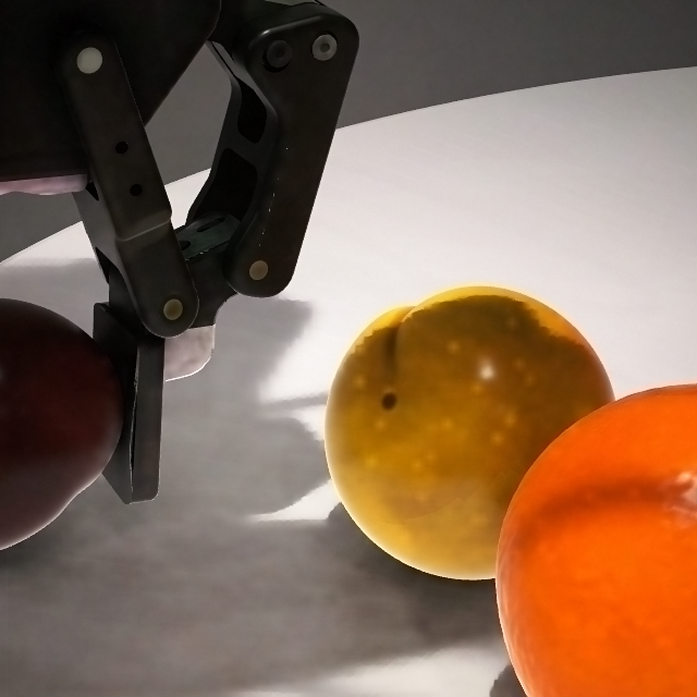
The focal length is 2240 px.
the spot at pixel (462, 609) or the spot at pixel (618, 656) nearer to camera The spot at pixel (618, 656), by the look of it.
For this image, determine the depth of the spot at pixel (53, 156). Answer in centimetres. The depth is 42.0 centimetres.
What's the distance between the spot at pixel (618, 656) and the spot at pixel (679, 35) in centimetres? I get 105.4 centimetres.
